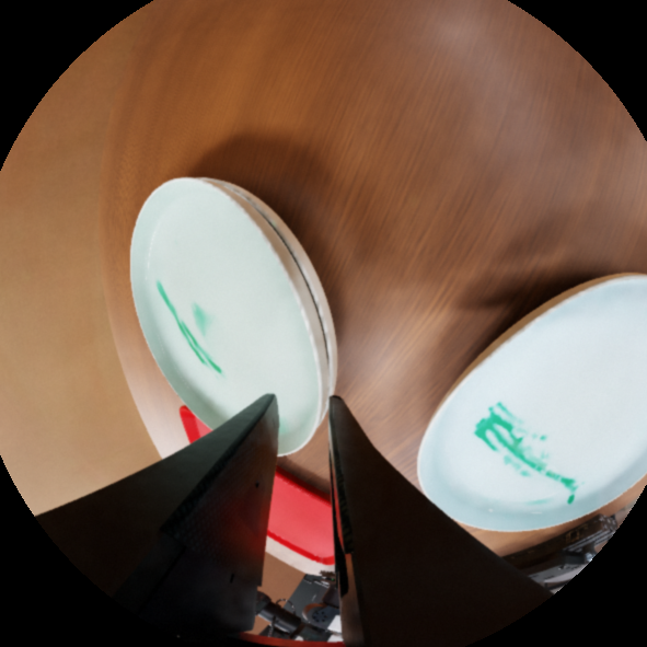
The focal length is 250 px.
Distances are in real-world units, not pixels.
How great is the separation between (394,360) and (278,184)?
0.105m

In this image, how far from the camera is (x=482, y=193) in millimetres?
71

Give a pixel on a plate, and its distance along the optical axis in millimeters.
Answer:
(193, 281), 143 millimeters

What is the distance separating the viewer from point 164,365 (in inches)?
7.60

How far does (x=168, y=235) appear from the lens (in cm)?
14.0

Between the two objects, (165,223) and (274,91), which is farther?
(165,223)

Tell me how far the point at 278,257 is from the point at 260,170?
0.066 m

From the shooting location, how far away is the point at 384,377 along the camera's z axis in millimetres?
124

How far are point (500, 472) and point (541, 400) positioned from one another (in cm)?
6.0

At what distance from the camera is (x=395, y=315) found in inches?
4.27

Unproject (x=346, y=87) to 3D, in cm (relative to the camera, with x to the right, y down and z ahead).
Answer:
(0.9, -10.4, 7.4)

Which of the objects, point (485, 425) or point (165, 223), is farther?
point (165, 223)

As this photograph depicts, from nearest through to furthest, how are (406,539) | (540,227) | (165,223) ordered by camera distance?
(406,539) → (540,227) → (165,223)

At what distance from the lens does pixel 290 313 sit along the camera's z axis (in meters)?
0.113

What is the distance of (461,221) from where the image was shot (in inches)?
3.14

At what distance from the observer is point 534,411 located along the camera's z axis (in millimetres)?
85

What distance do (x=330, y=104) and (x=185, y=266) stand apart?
127 millimetres

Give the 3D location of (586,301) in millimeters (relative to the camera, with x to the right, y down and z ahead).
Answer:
(103, -7, 57)
